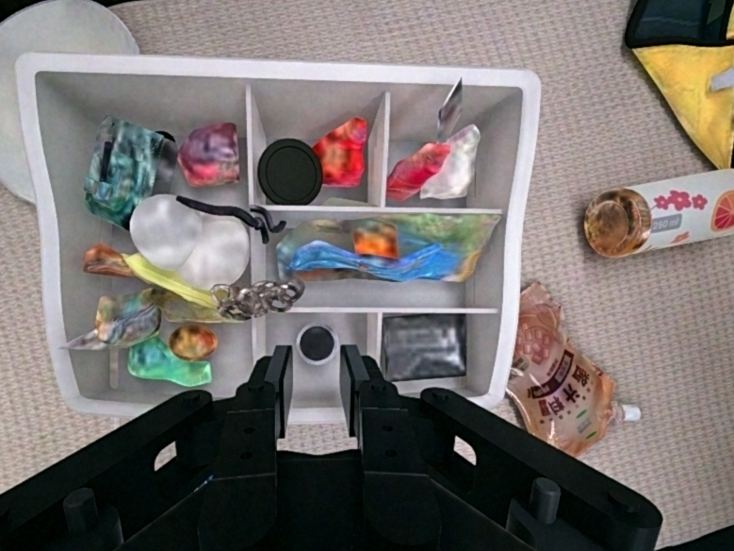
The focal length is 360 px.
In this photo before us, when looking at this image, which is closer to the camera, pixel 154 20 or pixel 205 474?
pixel 205 474

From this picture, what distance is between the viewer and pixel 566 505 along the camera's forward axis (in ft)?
0.247

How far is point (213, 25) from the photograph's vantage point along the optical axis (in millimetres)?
394

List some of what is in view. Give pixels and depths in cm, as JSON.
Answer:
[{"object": "blue packet", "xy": [399, 242], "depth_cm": 18.1}, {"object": "black hair tie", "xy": [196, 205], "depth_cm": 14.1}, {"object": "teal packet", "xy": [132, 172], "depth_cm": 15.5}]

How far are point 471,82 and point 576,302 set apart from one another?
34.1 cm

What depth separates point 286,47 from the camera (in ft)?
1.321

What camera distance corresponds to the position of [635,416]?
40.5 cm

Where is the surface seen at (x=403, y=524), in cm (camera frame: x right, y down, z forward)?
(0.5, 3.9, 5.4)

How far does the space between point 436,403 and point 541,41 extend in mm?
475

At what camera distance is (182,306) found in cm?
17.4

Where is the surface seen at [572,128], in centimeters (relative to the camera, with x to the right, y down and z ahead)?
(22.0, -15.6, 44.2)

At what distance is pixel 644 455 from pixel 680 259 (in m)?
0.222

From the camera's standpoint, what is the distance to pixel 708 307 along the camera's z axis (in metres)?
0.451

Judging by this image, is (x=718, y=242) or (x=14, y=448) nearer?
(x=14, y=448)

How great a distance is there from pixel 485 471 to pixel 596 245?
0.398 m

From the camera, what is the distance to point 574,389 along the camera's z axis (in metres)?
0.399

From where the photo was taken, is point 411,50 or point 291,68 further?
point 411,50

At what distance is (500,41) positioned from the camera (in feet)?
1.437
